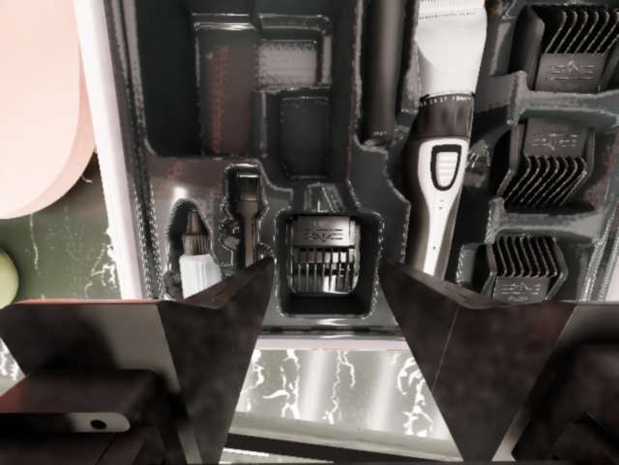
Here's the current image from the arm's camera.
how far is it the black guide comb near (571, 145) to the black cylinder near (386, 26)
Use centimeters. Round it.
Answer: ~12 cm
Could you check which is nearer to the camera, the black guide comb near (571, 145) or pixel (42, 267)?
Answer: The black guide comb near (571, 145).
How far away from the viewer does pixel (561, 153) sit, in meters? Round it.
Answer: Roughly 0.11 m from the viewpoint.
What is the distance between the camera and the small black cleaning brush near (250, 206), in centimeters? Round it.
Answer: Estimated at 11 cm.
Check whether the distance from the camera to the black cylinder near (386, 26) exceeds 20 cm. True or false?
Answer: false
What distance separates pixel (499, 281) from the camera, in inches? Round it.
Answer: Approximately 5 in.
